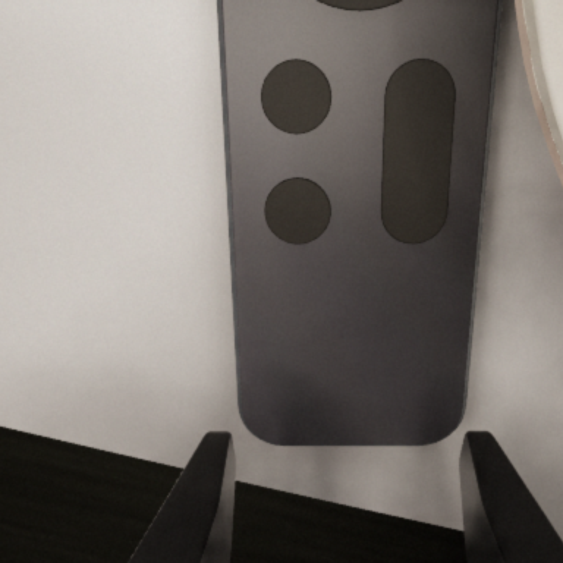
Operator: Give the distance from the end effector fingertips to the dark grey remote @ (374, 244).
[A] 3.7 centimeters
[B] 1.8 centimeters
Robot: [A]
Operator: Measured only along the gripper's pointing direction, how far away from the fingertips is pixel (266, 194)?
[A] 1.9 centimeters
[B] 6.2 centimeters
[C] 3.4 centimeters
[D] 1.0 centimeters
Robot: [C]
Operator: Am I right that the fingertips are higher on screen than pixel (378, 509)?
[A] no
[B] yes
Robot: [B]
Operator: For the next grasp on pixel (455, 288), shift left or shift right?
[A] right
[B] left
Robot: [A]
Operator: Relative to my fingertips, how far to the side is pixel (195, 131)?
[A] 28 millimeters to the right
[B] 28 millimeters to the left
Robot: [B]
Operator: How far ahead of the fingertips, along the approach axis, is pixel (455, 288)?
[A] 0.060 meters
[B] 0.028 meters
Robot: [B]
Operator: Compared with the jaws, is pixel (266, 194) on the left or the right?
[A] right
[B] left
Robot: [B]
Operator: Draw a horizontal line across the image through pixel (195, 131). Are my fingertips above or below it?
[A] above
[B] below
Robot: [B]
